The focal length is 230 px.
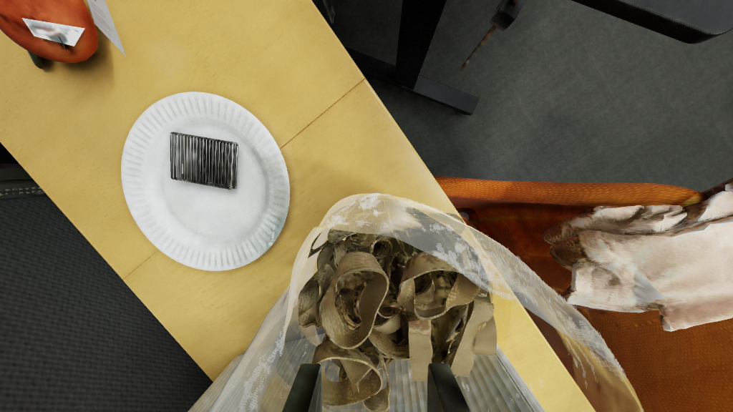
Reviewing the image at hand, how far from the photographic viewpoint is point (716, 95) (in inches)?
33.81

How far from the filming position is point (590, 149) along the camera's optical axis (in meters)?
0.93

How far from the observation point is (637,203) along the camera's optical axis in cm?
27.9

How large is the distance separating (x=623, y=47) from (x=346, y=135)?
4.136ft

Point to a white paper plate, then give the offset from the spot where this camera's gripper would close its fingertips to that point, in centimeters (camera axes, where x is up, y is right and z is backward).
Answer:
(212, 219), offset (4.6, -21.3, -22.8)

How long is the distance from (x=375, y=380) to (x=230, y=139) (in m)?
0.30

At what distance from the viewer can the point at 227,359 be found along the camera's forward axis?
0.35 metres

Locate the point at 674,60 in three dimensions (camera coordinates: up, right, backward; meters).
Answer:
(0.546, 1.155, -0.851)

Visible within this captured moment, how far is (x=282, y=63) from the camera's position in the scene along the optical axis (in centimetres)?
26.8

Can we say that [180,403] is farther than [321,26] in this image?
Yes

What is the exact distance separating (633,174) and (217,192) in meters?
1.44

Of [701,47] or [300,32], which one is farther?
[701,47]

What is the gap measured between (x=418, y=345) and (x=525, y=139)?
1.09m

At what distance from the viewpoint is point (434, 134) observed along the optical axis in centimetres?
96.8

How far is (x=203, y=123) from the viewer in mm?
283

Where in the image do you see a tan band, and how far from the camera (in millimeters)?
(462, 356), 133 millimeters

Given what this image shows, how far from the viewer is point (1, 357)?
9.90 inches

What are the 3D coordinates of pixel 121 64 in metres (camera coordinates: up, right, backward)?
(0.177, -0.307, -0.284)

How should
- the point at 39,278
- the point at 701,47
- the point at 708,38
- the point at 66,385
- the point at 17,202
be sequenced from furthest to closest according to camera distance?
1. the point at 701,47
2. the point at 17,202
3. the point at 39,278
4. the point at 66,385
5. the point at 708,38
